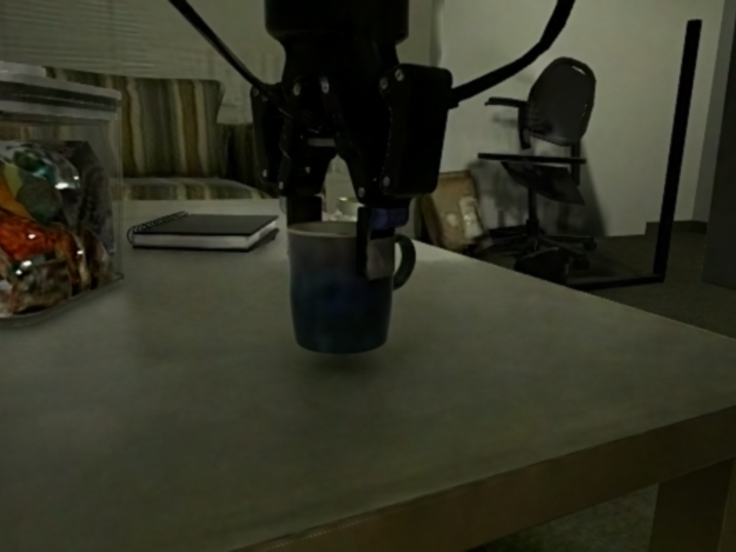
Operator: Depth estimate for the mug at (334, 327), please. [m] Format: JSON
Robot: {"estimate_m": 0.310}
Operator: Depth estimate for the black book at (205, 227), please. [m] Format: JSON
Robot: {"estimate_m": 0.708}
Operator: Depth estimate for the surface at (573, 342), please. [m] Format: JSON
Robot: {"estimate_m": 0.386}
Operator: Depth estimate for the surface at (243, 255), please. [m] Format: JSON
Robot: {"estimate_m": 0.650}
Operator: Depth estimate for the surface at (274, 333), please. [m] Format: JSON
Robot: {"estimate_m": 0.391}
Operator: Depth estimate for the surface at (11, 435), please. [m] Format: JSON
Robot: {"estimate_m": 0.251}
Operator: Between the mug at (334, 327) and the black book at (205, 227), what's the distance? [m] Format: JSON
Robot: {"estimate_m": 0.445}
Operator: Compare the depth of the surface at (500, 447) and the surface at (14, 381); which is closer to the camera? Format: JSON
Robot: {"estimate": "surface at (500, 447)"}
